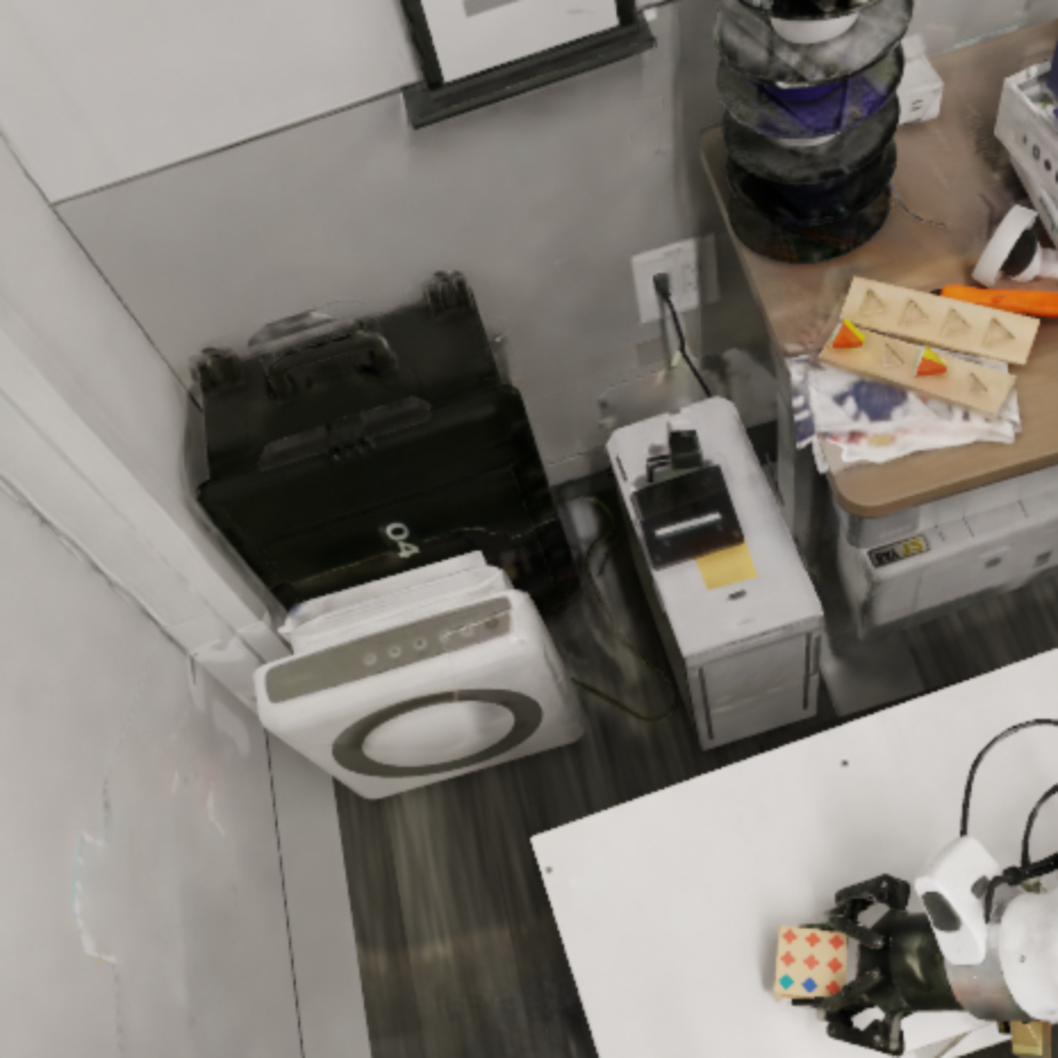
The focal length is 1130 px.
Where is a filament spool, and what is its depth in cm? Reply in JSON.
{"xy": [836, 35], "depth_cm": 117.5}
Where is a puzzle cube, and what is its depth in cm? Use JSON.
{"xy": [804, 974], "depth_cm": 94.8}
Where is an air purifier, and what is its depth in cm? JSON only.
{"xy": [426, 638], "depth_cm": 162.2}
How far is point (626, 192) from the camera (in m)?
1.62
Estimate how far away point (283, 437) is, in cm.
165.4
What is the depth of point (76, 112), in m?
1.35
